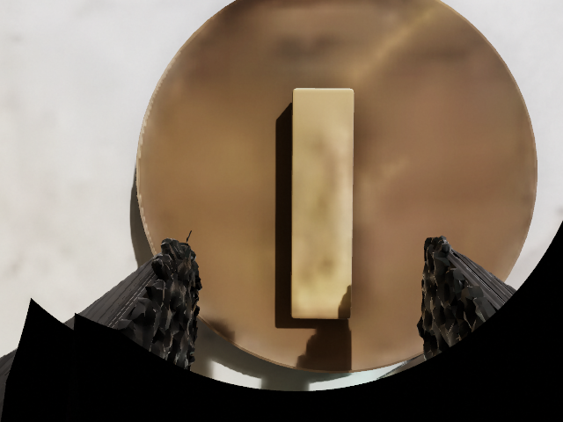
Along the camera's viewing axis, point [175, 81] is 15 cm out.
Point [281, 125] sits 15 cm from the camera.
Point [266, 199] lies at a distance from point [201, 386] of about 14 cm.
The scene depth at point [266, 199] is 15 cm.
Of the two, point [559, 236] and point [306, 90], the one nearest the camera is point [559, 236].
The depth of point [389, 229] is 15 cm.
A straight line from point [281, 125] to point [175, 81] would be 3 cm long.
